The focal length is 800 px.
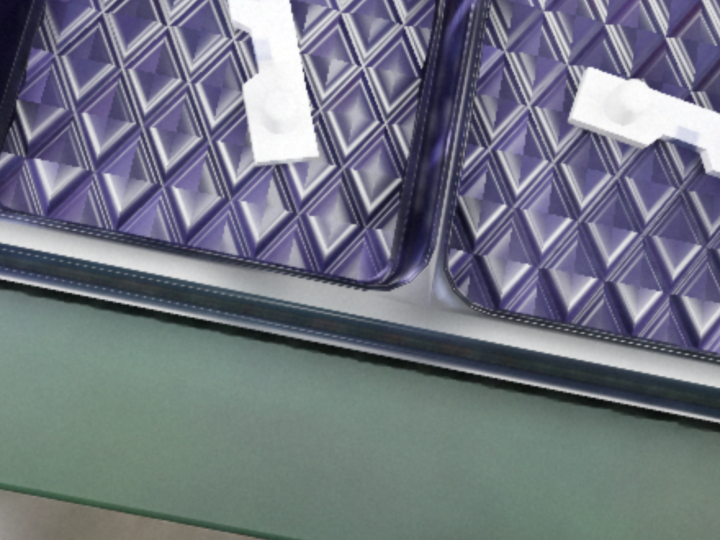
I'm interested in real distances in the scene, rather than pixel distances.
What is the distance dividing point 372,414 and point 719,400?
0.05m

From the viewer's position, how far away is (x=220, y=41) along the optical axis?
0.14m

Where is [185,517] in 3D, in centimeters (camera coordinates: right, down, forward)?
(-2.8, 3.9, 12.6)

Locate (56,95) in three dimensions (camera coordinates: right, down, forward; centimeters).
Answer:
(-5.2, -3.0, 13.3)

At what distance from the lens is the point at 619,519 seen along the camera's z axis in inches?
5.33

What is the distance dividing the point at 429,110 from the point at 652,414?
6.5 cm

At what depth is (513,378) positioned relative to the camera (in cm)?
12.9

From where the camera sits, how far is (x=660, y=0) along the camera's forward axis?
152 millimetres

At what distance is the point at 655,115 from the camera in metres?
0.14

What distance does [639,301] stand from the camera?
0.460 feet

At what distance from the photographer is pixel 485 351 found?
0.394 ft

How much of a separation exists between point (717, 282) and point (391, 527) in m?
0.07

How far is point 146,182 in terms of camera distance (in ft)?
0.43

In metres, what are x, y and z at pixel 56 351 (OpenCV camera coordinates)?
(-0.050, 0.013, 0.128)

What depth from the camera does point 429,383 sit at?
13.5 cm
